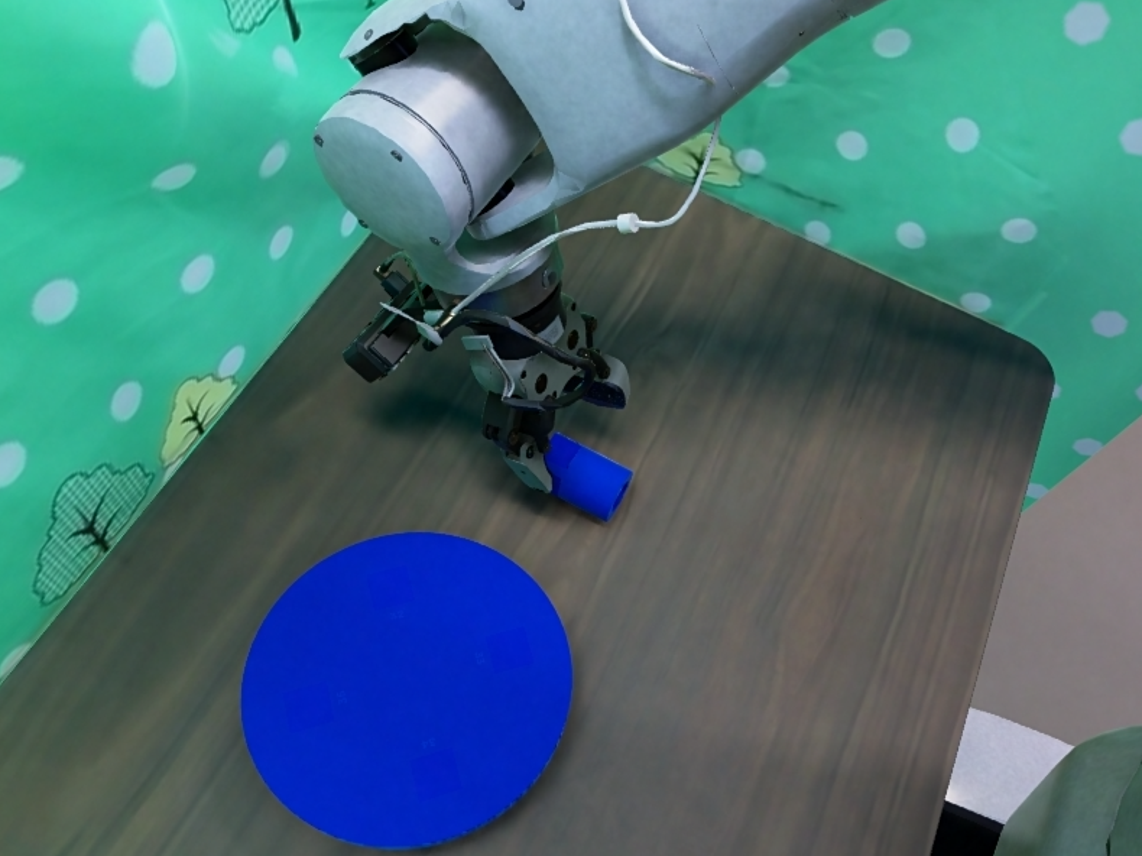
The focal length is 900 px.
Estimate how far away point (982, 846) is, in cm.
105.2
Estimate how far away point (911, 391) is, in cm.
79.3
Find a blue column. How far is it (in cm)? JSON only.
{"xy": [596, 485], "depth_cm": 65.5}
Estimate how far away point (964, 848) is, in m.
1.073
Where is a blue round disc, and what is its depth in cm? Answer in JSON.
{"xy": [454, 674], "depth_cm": 57.3}
